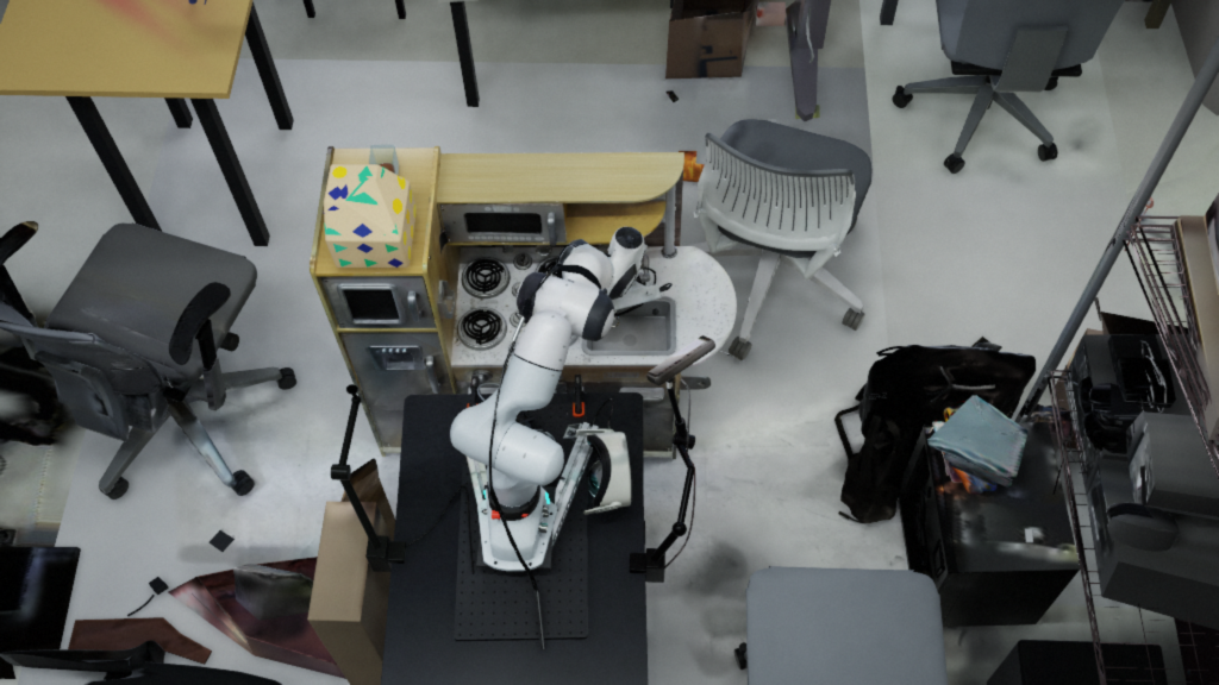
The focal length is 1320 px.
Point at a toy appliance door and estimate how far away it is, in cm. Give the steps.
Pixel: (393, 297)
Endpoints: (330, 302), (429, 302)
Size in the image = 429 − 330 = 99 px
Real size ≈ 24.9 cm
Depth = focal length × real size ÷ size in the image = 1320 × 24.9 ÷ 99 = 332.0 cm
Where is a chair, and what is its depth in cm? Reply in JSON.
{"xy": [106, 356], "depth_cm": 324.0}
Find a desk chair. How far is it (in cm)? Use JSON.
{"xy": [794, 220], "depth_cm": 378.5}
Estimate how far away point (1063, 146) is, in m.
4.580
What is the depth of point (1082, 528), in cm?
385.5
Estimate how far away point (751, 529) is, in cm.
387.3
